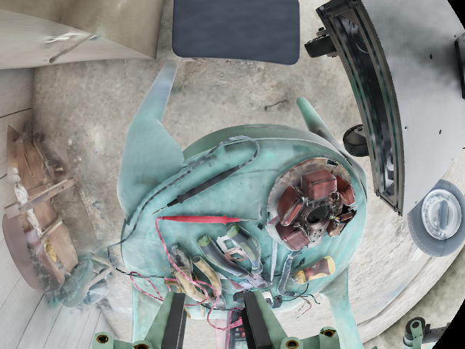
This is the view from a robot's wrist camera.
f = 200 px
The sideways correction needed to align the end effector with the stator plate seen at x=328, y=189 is 11.5 centimeters to the right.
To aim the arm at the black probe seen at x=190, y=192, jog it 2.2 centimeters to the left and 6.7 centimeters up.
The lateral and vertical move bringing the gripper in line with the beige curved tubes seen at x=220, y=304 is 1.8 centimeters to the right and 15.4 centimeters down.
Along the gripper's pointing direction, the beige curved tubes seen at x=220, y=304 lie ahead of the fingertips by 18.3 centimeters.
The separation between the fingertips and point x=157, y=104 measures 32.1 centimeters.
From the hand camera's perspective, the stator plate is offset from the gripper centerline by 7.1 centimeters up.
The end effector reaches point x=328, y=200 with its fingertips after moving 12.2 centimeters to the right, 5.8 centimeters up and 6.6 centimeters forward.
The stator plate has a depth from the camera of 17.3 centimeters.
